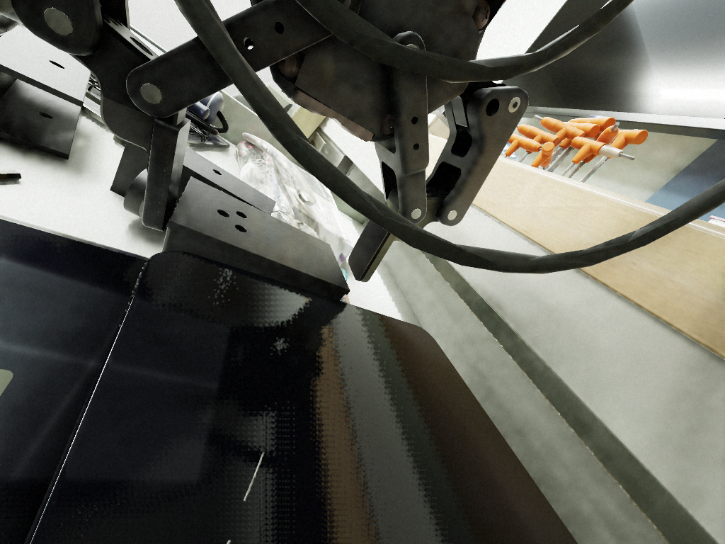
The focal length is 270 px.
Query: Which is farther out, the spot at pixel x=164, y=308 or the hex key near x=517, y=144?
Result: The hex key near x=517, y=144.
Query: am i right that the spot at pixel x=44, y=534 is further from camera than the spot at pixel x=408, y=285
Reply YES or NO.
Result: NO.
Query: The spot at pixel x=297, y=316 from the hex key near x=517, y=144, distance? Roughly is fine.
Result: 50 cm.
Query: Which is nearer to us in this shot, the spot at pixel x=182, y=138 or the spot at pixel x=103, y=326?
Result: The spot at pixel x=103, y=326.
Query: Depth to the spot at pixel x=297, y=316, please. Roughly is fine.
Result: 10 cm.
Query: Could you work out the distance between the spot at pixel x=103, y=326 and the spot at pixel x=164, y=308? Roughly is fine.
Result: 1 cm.
Query: What's the camera's distance to the spot at pixel x=573, y=110? Roughly is fine.
Result: 88 cm.
